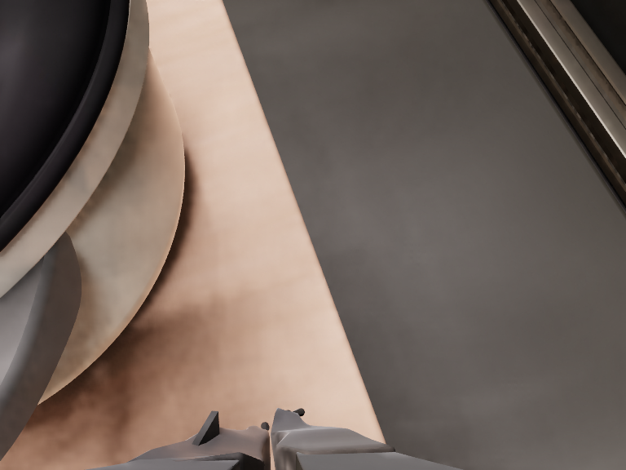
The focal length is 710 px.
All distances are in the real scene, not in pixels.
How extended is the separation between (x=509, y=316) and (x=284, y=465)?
0.191m

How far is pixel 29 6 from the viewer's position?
100 mm

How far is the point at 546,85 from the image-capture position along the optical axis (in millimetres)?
299

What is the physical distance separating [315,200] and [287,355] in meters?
0.148

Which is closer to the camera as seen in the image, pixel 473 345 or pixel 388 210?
pixel 473 345

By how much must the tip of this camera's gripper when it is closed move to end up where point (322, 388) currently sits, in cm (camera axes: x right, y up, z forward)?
(0.8, 0.0, 3.2)

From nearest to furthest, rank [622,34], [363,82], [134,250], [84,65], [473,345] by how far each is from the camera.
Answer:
[84,65]
[134,250]
[473,345]
[622,34]
[363,82]

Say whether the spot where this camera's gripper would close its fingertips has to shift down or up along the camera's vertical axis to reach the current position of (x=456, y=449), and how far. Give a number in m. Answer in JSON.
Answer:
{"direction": "down", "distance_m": 0.041}

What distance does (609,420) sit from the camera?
237 mm

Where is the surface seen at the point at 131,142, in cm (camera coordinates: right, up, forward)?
(-3.1, 1.6, 12.2)

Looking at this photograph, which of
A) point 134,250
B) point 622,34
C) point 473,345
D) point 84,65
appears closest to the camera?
point 84,65

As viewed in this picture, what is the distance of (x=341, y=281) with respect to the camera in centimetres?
27.1

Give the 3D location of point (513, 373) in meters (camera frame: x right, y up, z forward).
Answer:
(0.070, -0.048, 0.248)

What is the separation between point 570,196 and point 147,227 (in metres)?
0.193

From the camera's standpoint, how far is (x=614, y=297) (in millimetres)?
255

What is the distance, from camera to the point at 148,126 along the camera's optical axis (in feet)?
0.424

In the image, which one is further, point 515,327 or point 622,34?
point 622,34

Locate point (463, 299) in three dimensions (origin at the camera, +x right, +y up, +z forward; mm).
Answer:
(56, -24, 262)

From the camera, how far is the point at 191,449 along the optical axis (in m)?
0.084

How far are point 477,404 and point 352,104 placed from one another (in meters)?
0.137

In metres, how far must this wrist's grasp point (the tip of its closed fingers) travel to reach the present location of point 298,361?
0.035

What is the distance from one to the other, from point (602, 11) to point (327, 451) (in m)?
0.267

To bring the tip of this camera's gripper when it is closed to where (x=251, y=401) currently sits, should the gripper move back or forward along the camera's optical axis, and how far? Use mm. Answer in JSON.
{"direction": "forward", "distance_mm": 32}

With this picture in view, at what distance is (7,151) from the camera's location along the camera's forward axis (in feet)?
0.304

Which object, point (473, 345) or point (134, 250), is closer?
point (134, 250)

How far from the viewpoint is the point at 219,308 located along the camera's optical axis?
153mm
